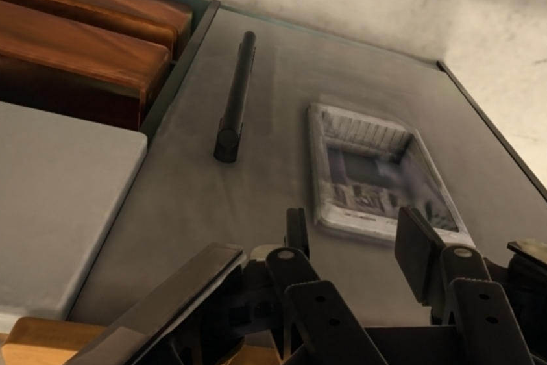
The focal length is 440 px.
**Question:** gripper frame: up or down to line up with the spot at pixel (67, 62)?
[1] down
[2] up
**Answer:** 2

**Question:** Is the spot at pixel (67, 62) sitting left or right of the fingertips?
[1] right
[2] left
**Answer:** 2

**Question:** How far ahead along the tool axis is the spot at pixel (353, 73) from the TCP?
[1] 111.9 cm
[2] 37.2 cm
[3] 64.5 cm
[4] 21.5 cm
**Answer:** 2

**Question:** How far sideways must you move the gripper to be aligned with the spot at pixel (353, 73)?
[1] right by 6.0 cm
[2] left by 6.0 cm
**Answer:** 1

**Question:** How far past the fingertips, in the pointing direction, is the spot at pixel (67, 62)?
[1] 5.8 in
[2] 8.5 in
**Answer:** 2

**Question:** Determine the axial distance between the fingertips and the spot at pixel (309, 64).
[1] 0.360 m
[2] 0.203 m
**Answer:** 1

